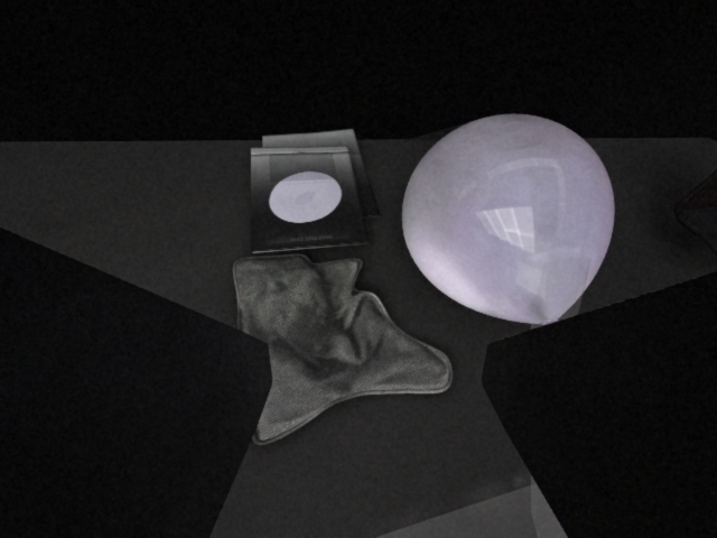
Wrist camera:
1. Next: the brown cup at <709, 200> or the balloon at <505, 202>, which is closer to the camera? Tell me briefly.
The balloon.
2. Next: the spot at pixel <364, 216> or the spot at pixel <578, 103>, which is closer to the camera? Tell me briefly.
The spot at pixel <364, 216>.
3. Next: the dark gray cloth at <305, 340> or the face mask packet at <295, 186>, which is closer to the camera? Tell me briefly.
The dark gray cloth.
4. Next: the spot at pixel <604, 470> or the spot at pixel <77, 46>, which is closer to the camera? Tell me briefly.
The spot at pixel <604, 470>.
